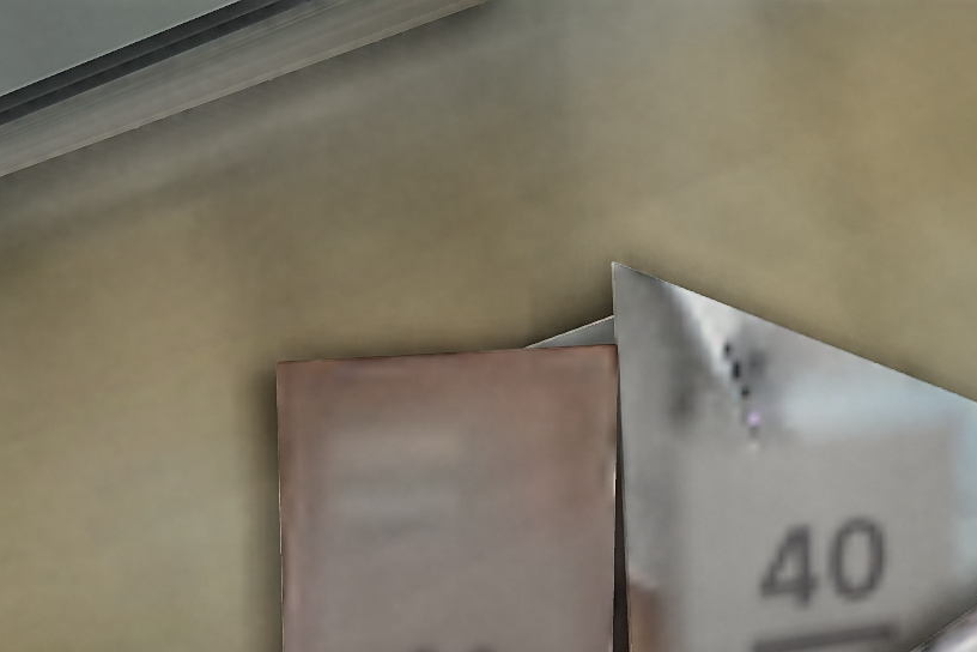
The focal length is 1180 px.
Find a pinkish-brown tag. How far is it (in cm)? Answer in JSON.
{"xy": [400, 605], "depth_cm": 11.1}
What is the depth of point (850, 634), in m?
0.117
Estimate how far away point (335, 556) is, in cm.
11.0
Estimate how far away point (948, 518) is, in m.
0.117
